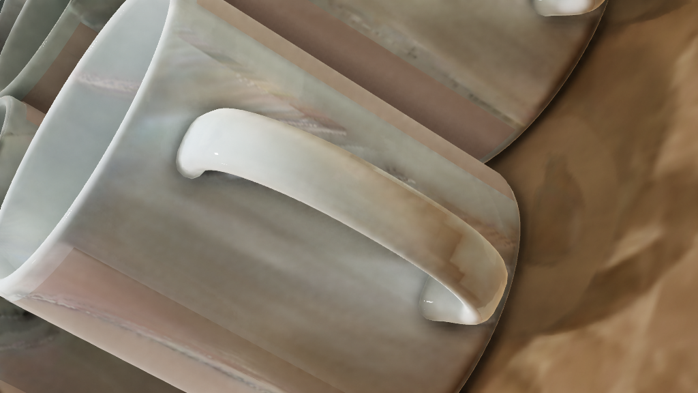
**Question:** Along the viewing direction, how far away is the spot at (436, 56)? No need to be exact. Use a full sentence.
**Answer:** The range from the camera to the spot at (436, 56) is 41 centimetres.

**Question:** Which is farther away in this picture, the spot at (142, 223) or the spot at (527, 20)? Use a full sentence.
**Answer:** When the spot at (142, 223) and the spot at (527, 20) are compared by camera distance, the farther is the spot at (527, 20).

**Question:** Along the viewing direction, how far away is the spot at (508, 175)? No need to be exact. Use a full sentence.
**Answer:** In camera coordinates, the spot at (508, 175) has a depth of 42 centimetres.

